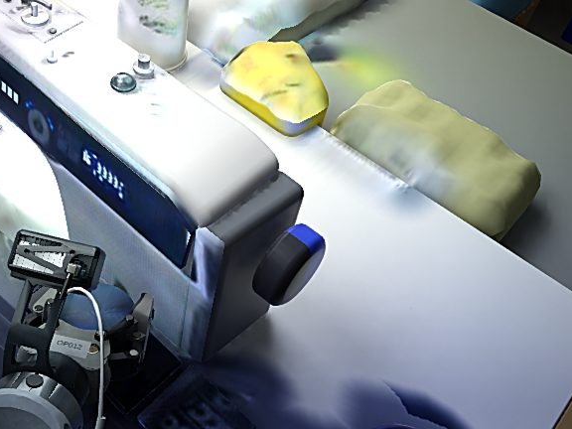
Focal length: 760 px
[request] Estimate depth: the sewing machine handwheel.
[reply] Around 620 millimetres
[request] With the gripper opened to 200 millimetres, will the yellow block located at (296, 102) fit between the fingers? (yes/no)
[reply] Yes
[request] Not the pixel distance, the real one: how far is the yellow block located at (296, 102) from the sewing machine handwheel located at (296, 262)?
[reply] Around 383 millimetres
